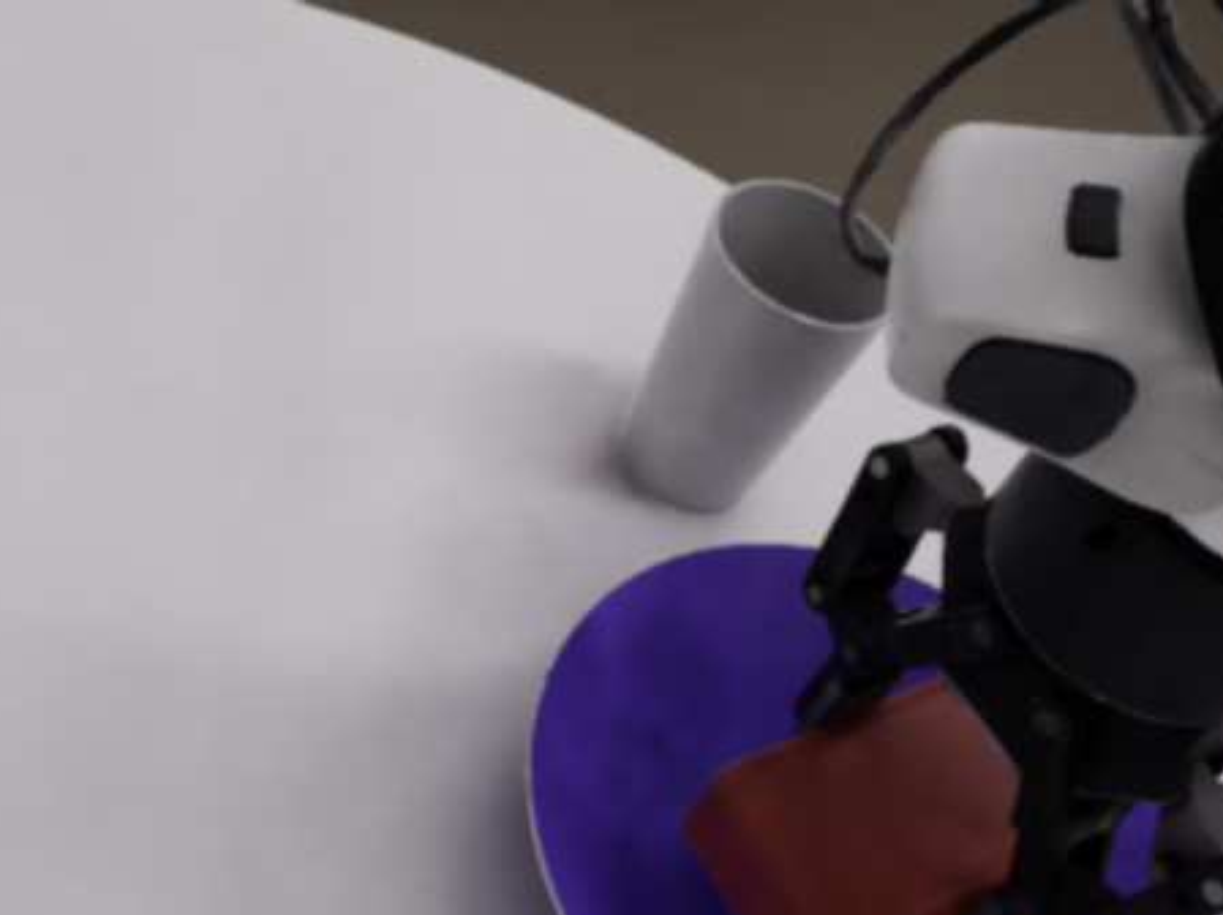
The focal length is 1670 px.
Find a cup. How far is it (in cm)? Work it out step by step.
Pixel: (685, 428)
Edge pixels: (692, 514), (829, 196)
Apparent size = √((829 − 692)² + (514 − 196)²) = 346 px
Actual size ≈ 11.4 cm
Depth = focal length × actual size ÷ apparent size = 1670 × 11.4 ÷ 346 = 55.0 cm
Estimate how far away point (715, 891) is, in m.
0.500
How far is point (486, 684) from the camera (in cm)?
52.5
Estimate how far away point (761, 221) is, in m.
0.553
